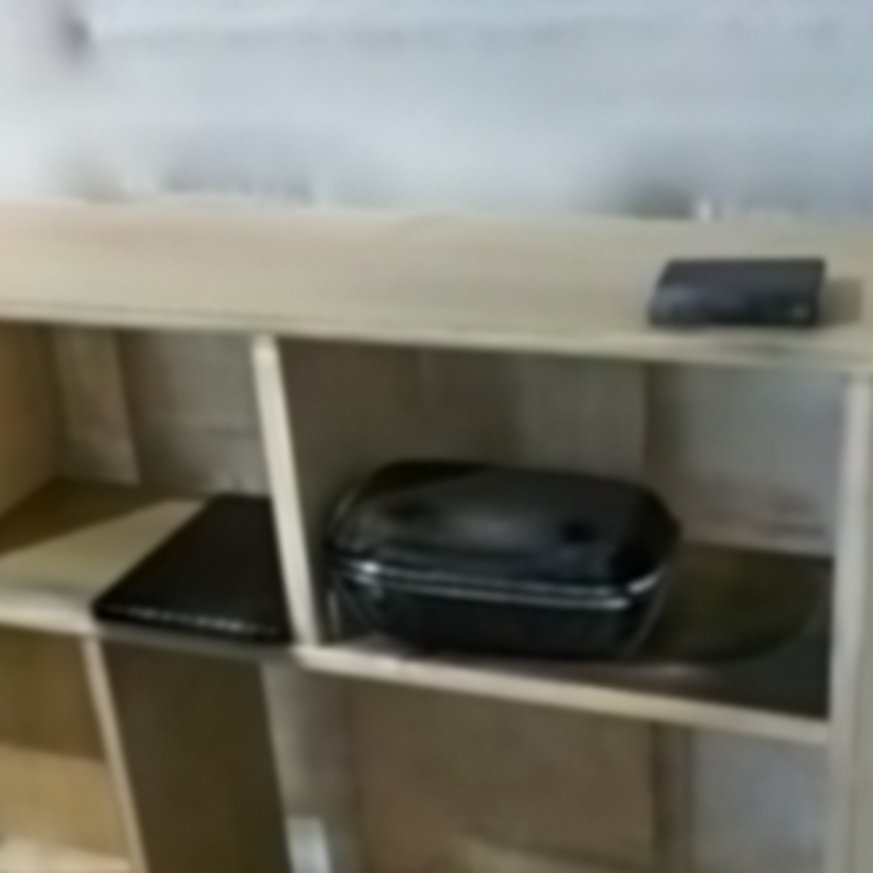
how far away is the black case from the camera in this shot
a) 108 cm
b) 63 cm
a)
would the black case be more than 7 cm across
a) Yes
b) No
a)
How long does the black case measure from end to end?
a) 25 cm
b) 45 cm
a)
